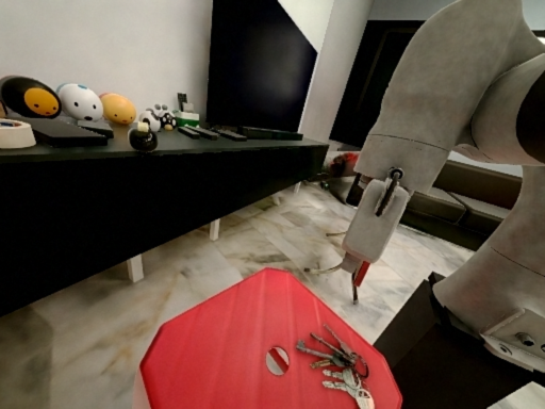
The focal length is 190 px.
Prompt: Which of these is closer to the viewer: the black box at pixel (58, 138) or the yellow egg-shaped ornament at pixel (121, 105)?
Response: The black box.

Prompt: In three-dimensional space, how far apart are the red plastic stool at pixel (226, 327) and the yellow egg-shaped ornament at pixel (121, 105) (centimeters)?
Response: Approximately 82.5 cm.

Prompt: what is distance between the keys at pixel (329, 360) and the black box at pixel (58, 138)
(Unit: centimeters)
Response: Approximately 66.0 cm.

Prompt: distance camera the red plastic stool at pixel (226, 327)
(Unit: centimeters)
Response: Approximately 27.6 cm.

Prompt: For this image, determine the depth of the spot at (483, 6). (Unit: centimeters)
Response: Approximately 15.6 cm.

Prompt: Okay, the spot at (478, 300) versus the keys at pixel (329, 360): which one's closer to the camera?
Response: The keys at pixel (329, 360).

